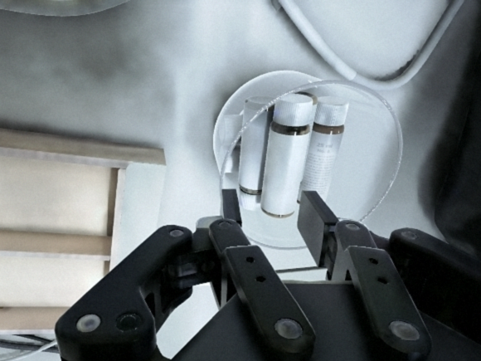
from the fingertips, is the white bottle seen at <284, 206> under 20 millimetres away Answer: No.
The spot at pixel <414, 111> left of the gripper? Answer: No.
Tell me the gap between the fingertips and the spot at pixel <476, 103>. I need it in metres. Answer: roughly 0.206 metres
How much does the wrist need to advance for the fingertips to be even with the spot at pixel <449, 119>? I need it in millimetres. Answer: Close to 130 millimetres.
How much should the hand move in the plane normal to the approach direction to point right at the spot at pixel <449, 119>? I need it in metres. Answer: The sideways and vertical offset from the gripper's axis to the spot at pixel <449, 119> is 0.175 metres right and 0.021 metres up.
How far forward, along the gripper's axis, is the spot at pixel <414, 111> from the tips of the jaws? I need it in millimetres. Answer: 124 millimetres.
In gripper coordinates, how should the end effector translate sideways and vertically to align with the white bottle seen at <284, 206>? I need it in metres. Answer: Move the gripper 0.020 metres right and 0.019 metres down.
